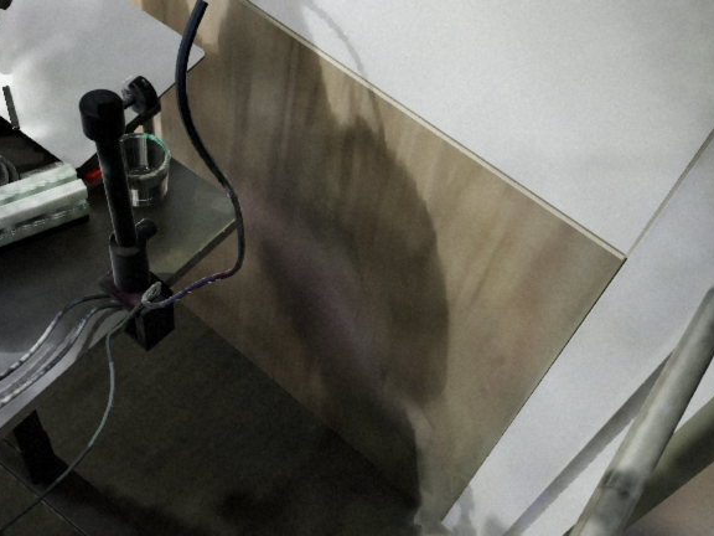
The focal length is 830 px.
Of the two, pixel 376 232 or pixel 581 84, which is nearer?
pixel 581 84

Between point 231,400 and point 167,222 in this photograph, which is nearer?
point 167,222

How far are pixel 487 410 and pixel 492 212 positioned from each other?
0.39 m

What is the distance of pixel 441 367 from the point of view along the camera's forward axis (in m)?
1.29

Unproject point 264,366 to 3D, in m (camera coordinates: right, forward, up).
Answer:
(-0.193, 1.727, -0.206)

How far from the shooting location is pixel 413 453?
1523 mm

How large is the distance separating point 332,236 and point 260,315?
384mm

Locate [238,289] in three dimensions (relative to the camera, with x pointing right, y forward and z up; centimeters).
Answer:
(-22.8, 159.3, -4.2)

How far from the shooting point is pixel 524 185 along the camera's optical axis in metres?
0.95

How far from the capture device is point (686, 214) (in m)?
0.83

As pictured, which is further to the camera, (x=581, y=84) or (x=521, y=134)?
(x=521, y=134)

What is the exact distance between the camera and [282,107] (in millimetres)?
1163

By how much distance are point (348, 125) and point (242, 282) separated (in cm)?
55.8

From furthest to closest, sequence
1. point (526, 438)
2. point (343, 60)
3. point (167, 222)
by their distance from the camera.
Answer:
point (526, 438) > point (343, 60) > point (167, 222)

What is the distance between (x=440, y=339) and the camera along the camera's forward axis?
124.7 centimetres

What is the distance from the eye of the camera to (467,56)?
89.4 cm

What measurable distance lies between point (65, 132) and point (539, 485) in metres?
0.88

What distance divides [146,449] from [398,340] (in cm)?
60.1

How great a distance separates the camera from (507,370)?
1184mm

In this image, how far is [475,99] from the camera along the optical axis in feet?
3.03

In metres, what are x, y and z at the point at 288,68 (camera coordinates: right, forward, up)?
(-0.092, 1.104, 0.266)

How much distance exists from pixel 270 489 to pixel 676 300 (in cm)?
95.1

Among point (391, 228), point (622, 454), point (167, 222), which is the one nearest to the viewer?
point (622, 454)
